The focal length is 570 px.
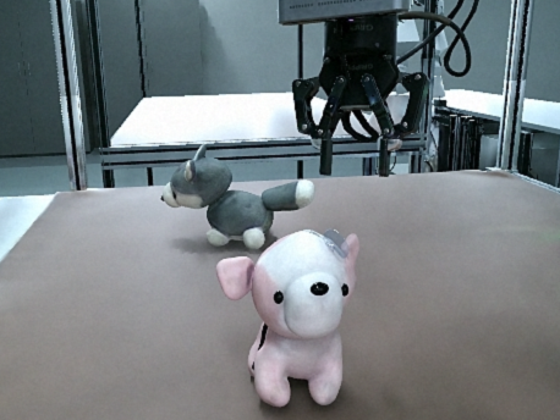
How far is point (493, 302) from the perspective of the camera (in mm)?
809

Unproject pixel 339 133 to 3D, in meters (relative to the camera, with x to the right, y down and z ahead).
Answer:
(0.226, -0.293, 2.201)

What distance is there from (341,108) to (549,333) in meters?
0.391

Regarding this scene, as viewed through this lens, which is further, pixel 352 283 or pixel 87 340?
pixel 87 340

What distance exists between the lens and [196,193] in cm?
99.1

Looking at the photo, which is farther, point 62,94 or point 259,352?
point 62,94

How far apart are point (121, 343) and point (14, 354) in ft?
0.418

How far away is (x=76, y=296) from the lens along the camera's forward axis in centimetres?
83.0

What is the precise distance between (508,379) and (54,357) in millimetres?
513

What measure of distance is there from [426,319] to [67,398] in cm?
45.2

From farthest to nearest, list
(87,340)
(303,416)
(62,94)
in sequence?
1. (62,94)
2. (87,340)
3. (303,416)

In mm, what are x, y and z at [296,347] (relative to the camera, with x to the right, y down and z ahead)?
(16, 135, 560)

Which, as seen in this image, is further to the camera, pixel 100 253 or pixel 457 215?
pixel 457 215

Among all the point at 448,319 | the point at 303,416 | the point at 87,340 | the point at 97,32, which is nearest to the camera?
the point at 303,416

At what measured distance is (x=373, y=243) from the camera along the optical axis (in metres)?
1.051

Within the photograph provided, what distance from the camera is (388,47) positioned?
573 millimetres

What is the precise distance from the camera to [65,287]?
86.1 cm

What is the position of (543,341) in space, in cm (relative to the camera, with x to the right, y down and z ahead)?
(31.5, 15.8, 70.3)

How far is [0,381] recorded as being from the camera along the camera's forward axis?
611 millimetres

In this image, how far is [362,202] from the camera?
1333 mm

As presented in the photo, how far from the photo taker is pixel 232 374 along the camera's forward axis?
0.629 meters

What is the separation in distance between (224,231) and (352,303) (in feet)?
0.998

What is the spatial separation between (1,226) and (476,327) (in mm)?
989
